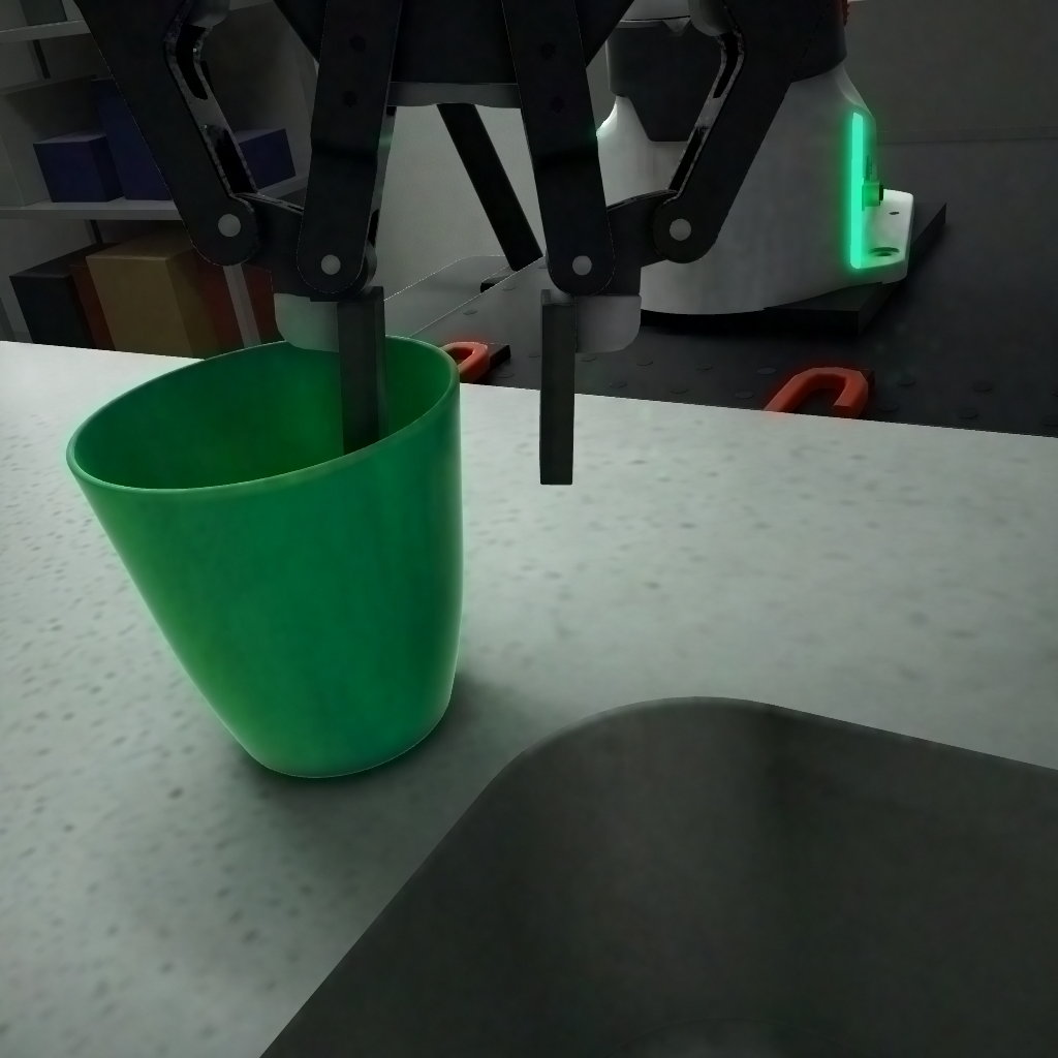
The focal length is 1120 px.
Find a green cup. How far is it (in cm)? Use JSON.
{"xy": [305, 612], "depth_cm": 21.0}
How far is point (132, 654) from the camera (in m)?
0.301
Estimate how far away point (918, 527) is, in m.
0.303
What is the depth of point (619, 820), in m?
0.265
